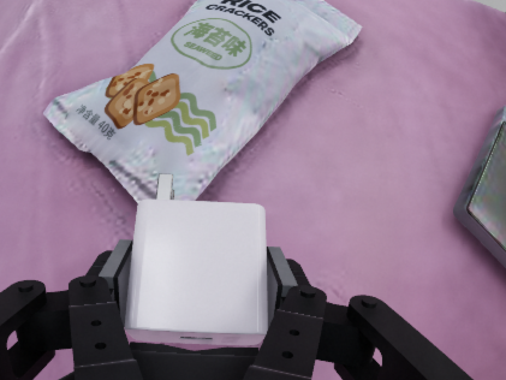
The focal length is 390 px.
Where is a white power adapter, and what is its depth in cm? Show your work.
Position in the image: (194, 289)
Edge pixels: (195, 343), (202, 201)
Span in the image = √((202 − 195)² + (343 − 201)²) = 142 px
True span ≈ 5.4 cm
Distance from the camera = focal length × true span ÷ span in the image = 390 × 5.4 ÷ 142 = 14.8 cm
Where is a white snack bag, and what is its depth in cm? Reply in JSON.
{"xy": [255, 71], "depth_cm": 22.0}
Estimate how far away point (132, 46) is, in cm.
25.9
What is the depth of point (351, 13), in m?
0.271
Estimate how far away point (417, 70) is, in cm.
26.6
